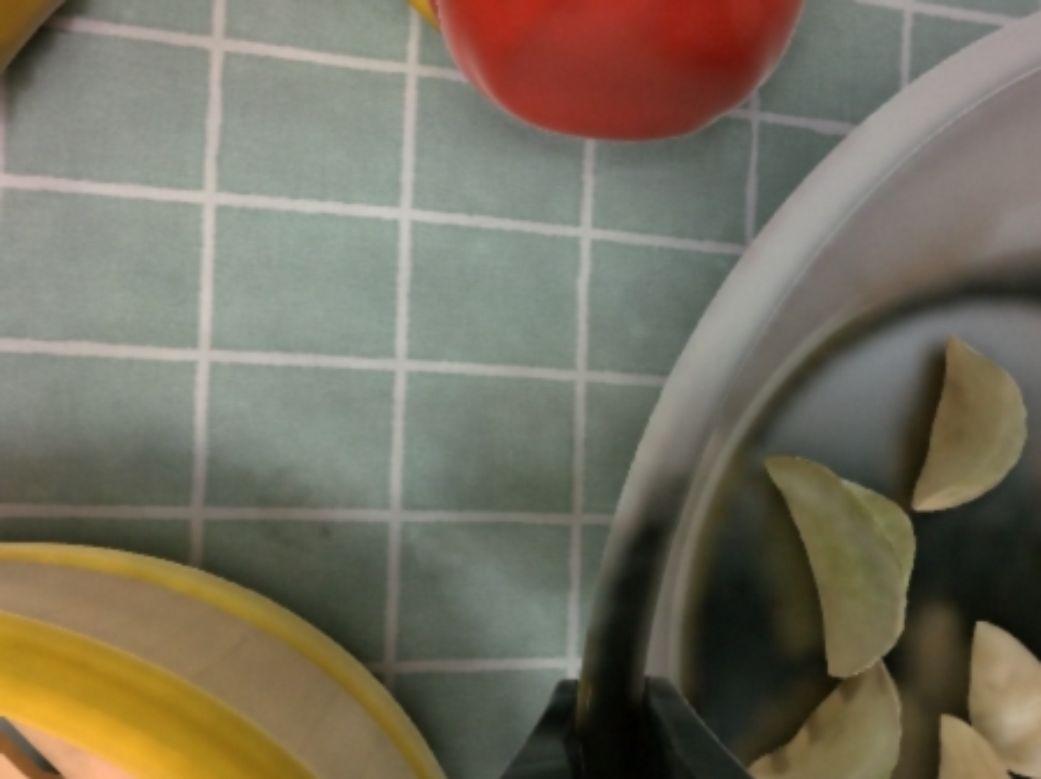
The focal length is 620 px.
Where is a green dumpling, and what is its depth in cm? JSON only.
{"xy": [847, 566], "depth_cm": 15.3}
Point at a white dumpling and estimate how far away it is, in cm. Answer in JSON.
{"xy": [1021, 692], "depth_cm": 16.0}
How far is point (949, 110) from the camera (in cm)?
10.1
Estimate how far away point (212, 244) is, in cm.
15.4
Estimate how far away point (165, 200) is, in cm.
15.2
